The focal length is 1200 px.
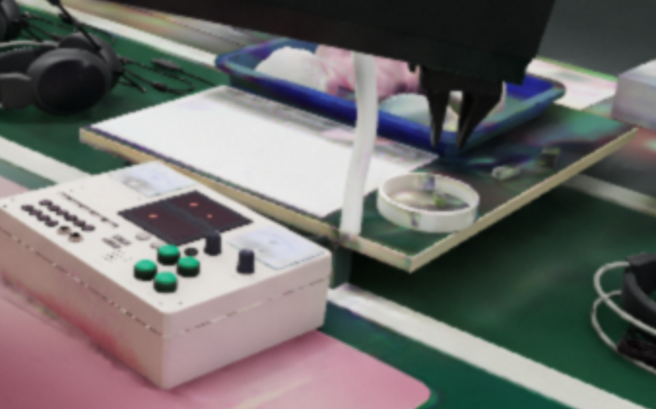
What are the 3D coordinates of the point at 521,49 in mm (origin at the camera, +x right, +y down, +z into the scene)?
(108, -87, 672)

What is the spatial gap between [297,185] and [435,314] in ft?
0.610

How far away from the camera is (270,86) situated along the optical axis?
1330mm

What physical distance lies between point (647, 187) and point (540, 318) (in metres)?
0.383

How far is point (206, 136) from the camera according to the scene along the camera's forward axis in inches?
48.75

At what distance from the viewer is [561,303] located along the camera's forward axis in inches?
43.76

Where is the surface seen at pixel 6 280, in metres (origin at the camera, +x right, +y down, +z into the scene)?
(-0.280, 0.066, 1.051)

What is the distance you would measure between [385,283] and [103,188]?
27.1cm

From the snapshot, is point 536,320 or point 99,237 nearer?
point 99,237

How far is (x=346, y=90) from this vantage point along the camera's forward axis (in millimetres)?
1410

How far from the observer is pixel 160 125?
1.257 metres

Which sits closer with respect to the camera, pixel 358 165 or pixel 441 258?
pixel 358 165

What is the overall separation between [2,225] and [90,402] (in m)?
0.212

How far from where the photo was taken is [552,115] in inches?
55.37

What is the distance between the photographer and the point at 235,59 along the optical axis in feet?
4.604

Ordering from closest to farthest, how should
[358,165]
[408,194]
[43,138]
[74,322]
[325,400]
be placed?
[325,400], [74,322], [358,165], [408,194], [43,138]

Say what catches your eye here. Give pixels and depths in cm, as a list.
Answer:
- white sheet [243, 134]: 125.3 cm
- white electronic box [171, 287]: 90.8 cm
- black headset [70, 76]: 140.8 cm

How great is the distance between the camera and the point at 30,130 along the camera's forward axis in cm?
139.2
